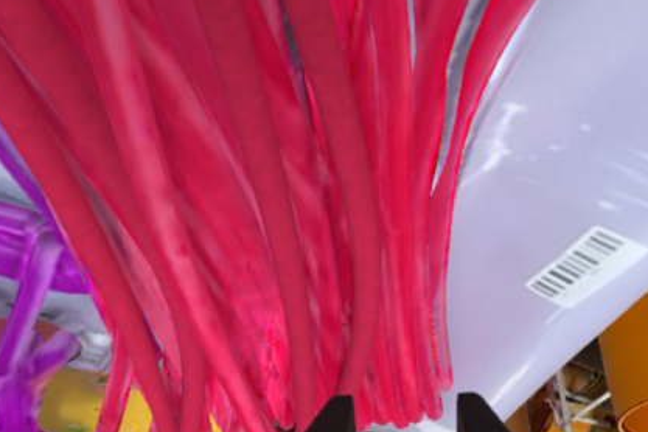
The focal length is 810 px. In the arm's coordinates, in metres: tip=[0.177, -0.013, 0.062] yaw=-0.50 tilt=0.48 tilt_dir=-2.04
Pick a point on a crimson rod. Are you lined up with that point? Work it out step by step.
Crimson rod: at (64, 196)
Where the gripper would land: (392, 65)
Offset right in the image ≈ -0.071 m
Offset up in the image ≈ -0.024 m
Image right, in the arm's axes = (cos(yaw), sin(yaw)) = (cos(-0.50), sin(-0.50)) = (0.878, -0.479)
Image up, in the arm's axes = (-sin(yaw), cos(yaw)) = (0.479, 0.878)
Move = offset right × image right + offset up × image up = -0.071 × (0.878, -0.479) + (-0.024) × (0.479, 0.878) = (-0.074, 0.013) m
Target = tip + move = (0.177, -0.013) + (-0.074, 0.013) = (0.103, 0.000) m
Distance to move = √((-0.074)² + 0.013²) = 0.075 m
Lined up (within 0.02 m)? 0.075 ≥ 0.02, so no
